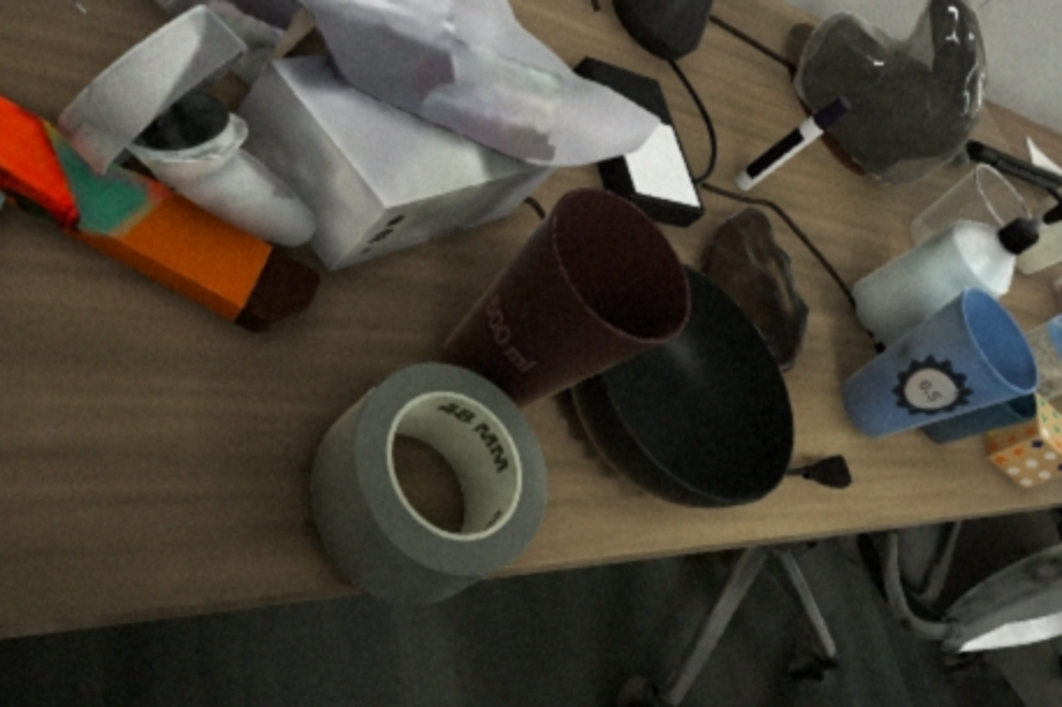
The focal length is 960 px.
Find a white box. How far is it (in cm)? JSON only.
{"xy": [386, 186], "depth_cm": 50.1}
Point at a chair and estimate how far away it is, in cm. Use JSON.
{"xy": [1033, 596], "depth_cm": 95.8}
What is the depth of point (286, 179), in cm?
52.6
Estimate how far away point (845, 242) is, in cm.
94.3
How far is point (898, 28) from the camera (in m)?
1.273
